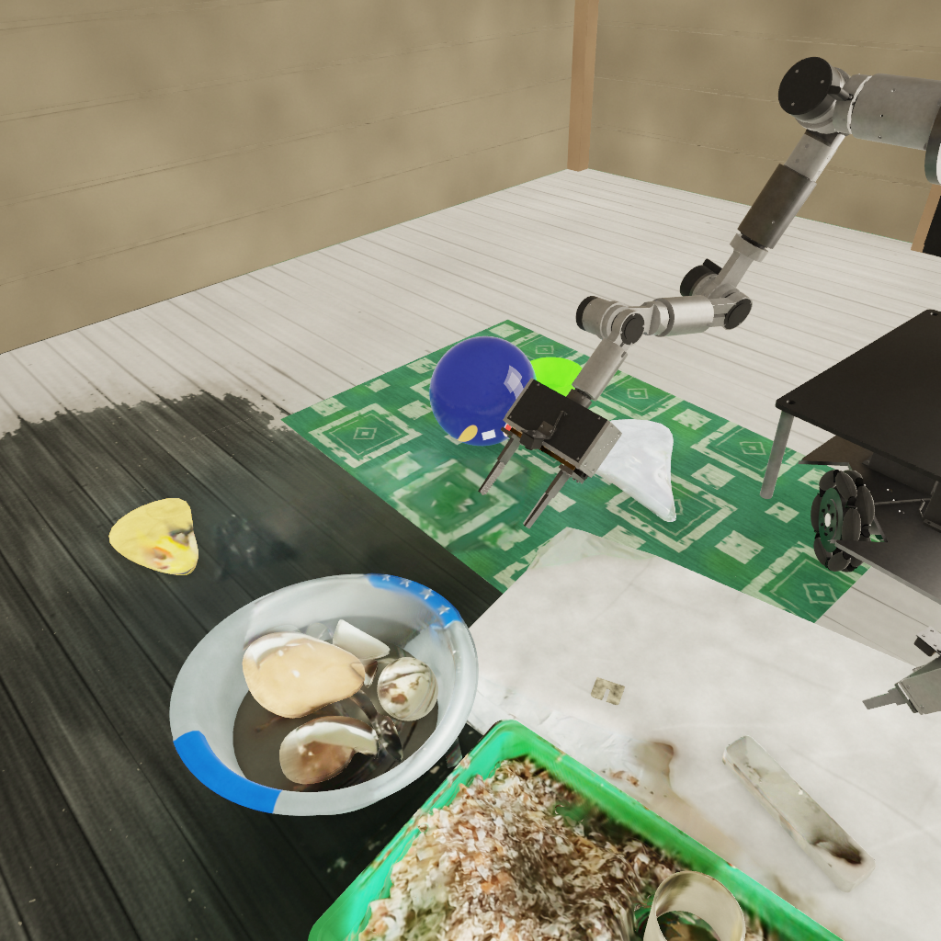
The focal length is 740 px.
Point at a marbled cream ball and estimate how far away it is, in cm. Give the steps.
Pixel: (401, 684)
Edges: (382, 672), (432, 697)
Size in the image = √((432 - 382)² + (697 - 672)²) = 56 px
Actual size ≈ 7.9 cm
Depth = focal length × actual size / size in the image = 740 × 7.9 / 56 = 104.4 cm
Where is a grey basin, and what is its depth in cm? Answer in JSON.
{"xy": [429, 633], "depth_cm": 108.7}
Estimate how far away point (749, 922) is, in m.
0.851
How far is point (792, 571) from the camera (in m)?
1.314
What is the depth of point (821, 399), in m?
1.145
